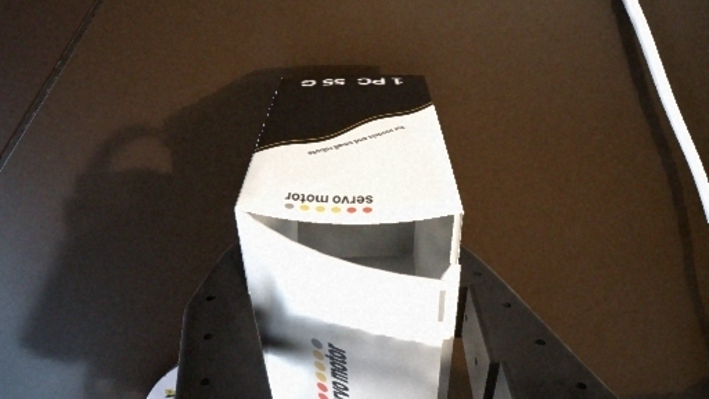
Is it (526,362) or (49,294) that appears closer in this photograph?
(526,362)

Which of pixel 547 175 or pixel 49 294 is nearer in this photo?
pixel 547 175

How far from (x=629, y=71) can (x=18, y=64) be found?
0.172 meters

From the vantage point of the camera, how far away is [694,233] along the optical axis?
202mm

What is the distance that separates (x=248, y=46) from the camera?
0.161m

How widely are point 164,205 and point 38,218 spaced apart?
4.2 centimetres

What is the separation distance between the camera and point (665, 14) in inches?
6.26

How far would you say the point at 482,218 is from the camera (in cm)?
19.5

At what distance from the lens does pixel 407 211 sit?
0.309ft

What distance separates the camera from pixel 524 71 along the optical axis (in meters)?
0.167

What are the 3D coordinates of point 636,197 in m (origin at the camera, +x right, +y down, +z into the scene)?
(0.093, -0.001, 0.193)

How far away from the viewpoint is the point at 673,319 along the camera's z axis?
0.225 meters

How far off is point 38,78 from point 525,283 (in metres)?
0.171

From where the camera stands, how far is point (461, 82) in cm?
16.8

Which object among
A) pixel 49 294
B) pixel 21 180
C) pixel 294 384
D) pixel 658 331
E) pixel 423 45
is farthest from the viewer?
pixel 658 331

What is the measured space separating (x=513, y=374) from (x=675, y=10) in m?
0.122

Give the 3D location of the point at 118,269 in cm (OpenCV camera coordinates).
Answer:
(-8.2, 2.4, 20.3)
